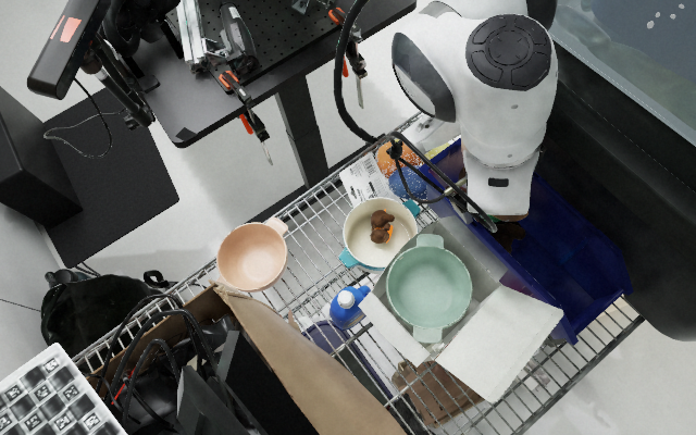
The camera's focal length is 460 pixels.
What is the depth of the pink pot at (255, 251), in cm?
78.6
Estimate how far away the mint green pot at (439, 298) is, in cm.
63.2
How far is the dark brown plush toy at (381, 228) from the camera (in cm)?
78.5
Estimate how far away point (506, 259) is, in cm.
64.8
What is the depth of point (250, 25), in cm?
97.8
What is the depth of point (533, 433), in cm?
133.1
